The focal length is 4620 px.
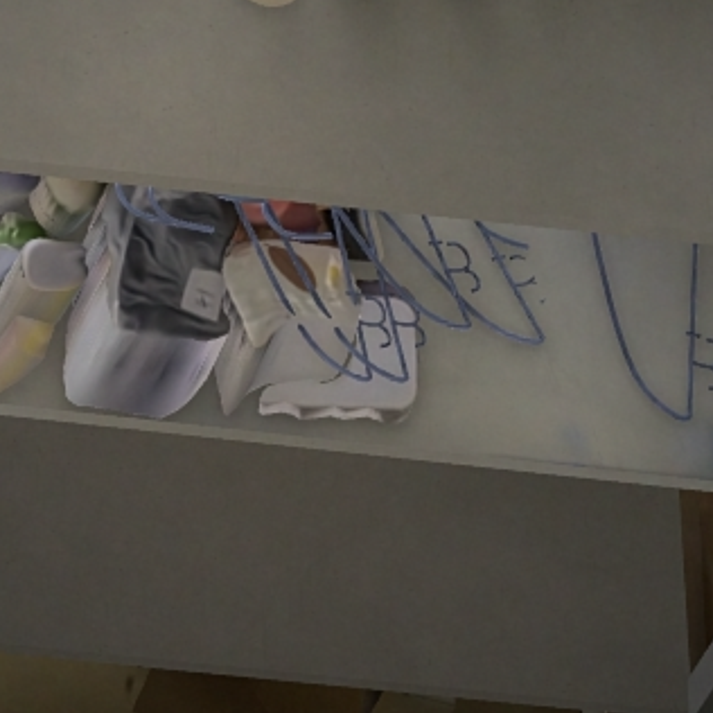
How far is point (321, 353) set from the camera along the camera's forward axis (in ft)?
14.140

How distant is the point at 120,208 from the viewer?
4.345 meters

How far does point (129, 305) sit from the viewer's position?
4261 mm

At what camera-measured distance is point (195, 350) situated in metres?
4.270

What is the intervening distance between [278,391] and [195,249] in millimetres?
156

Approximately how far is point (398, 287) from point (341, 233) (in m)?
0.093

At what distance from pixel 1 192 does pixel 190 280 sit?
20.0 centimetres

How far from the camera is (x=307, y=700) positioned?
5.160 metres

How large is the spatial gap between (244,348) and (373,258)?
173mm

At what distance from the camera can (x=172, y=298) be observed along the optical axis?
4.288 metres

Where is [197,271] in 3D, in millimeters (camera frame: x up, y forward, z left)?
(79, 4321, 149)

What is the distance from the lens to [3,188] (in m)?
4.346

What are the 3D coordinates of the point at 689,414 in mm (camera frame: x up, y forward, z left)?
(-55, 4426, -318)

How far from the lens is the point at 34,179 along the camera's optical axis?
4360mm

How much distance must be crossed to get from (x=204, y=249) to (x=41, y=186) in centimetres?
16.7

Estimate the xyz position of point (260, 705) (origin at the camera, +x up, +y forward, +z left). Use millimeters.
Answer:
(-387, 5143, 107)

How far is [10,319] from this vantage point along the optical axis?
14.000 feet

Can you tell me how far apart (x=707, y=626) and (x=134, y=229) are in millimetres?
1028
